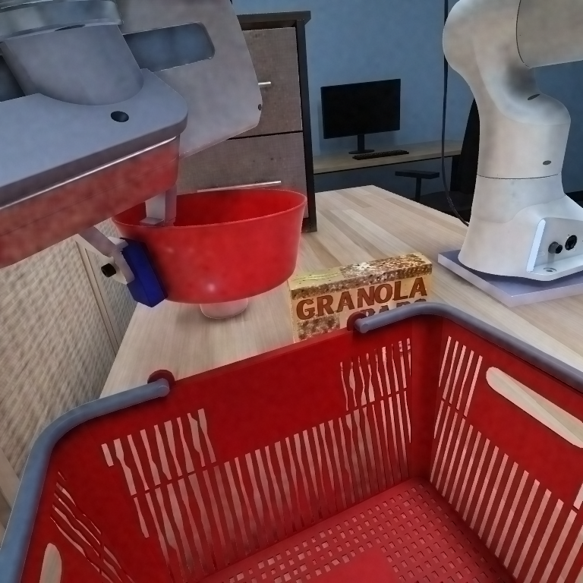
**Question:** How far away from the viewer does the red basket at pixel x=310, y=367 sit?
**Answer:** It's 0.269 m away.

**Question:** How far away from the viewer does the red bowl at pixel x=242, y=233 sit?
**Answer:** It's 0.192 m away.

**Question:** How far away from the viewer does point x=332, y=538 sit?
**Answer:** It's 0.281 m away.

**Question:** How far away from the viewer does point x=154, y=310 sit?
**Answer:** It's 0.667 m away.

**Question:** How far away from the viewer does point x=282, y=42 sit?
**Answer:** It's 0.807 m away.

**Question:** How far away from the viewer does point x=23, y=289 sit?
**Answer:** It's 0.411 m away.

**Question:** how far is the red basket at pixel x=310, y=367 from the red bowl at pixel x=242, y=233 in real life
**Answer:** Somewhere around 0.119 m.

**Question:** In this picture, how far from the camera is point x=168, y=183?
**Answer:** Around 0.162 m.

